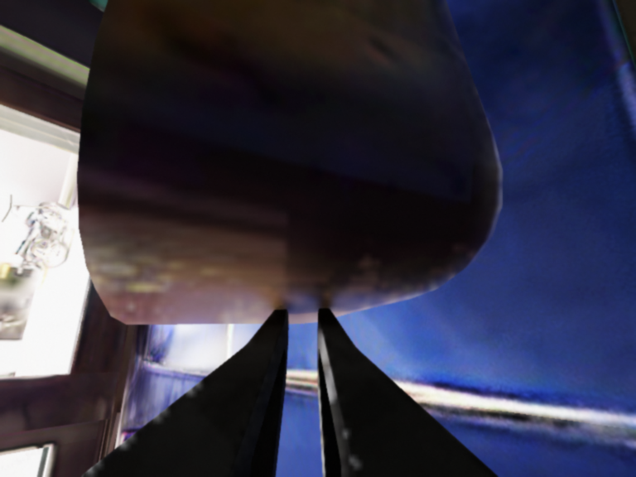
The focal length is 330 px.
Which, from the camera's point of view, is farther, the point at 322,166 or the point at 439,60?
the point at 439,60

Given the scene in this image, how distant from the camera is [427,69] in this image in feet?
0.274

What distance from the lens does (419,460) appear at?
45mm

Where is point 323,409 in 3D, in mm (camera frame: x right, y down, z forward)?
(2, 49, 94)

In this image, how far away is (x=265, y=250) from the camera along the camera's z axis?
0.206ft

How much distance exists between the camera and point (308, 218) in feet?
0.201

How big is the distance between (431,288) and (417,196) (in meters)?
0.032

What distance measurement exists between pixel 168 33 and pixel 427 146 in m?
0.053

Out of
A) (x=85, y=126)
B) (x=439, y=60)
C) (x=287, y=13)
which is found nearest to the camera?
(x=85, y=126)

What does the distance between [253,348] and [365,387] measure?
29 mm

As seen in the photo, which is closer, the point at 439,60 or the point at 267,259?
the point at 267,259

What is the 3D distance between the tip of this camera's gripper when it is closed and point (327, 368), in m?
0.041

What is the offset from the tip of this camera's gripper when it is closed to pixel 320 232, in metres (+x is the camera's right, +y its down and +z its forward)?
(0.006, -0.030, -0.053)

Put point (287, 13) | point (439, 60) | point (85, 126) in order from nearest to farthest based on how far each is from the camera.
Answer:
1. point (85, 126)
2. point (287, 13)
3. point (439, 60)

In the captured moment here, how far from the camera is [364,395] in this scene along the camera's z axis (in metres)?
0.060

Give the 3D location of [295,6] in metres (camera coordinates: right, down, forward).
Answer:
(-0.005, -0.050, 0.070)

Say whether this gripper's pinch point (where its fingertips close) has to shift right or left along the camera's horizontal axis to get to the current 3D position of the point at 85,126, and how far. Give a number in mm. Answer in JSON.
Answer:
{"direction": "left", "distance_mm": 27}

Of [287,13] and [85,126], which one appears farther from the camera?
[287,13]

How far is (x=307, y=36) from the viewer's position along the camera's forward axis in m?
0.068

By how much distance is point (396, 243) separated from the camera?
0.234 feet

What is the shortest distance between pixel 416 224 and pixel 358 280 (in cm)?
1.9

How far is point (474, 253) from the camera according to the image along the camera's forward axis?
8.2 centimetres

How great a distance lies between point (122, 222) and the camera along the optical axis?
2.06 inches

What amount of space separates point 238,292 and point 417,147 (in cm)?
5.2

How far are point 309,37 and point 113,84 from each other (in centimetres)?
4.0

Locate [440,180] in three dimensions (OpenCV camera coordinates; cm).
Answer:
(2.7, -1.3, 7.2)
